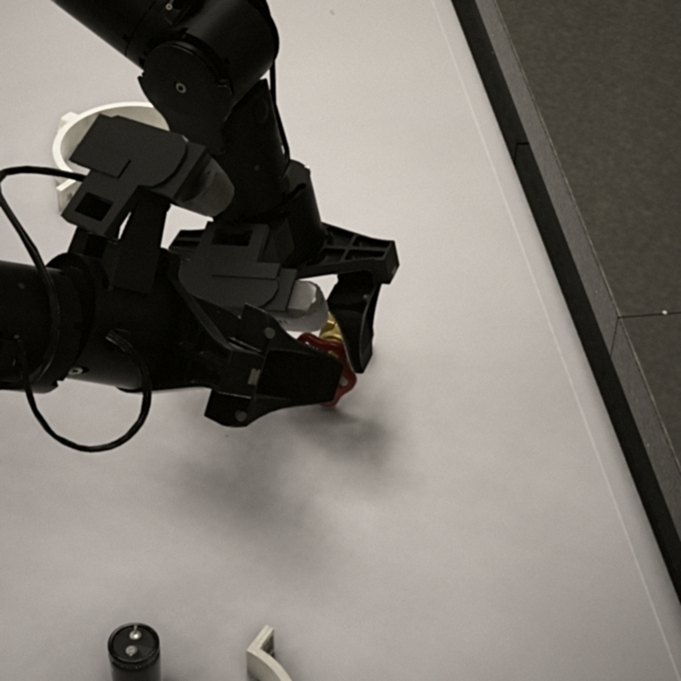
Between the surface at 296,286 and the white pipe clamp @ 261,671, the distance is 8.4 inches.
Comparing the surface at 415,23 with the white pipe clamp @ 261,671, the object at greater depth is the surface at 415,23.
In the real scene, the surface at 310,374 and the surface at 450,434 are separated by 11.5 inches, point to point.
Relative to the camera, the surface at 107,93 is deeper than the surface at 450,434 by 10.9 inches.
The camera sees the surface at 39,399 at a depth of 43.2 inches.
